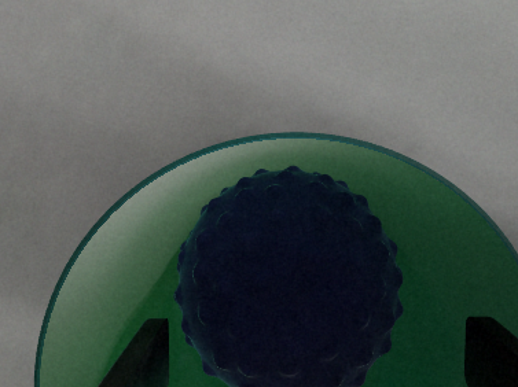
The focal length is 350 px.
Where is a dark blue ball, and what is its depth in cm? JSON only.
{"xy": [293, 316], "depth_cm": 9.6}
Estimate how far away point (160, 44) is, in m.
0.179
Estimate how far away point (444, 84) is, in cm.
18.1
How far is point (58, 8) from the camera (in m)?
0.178
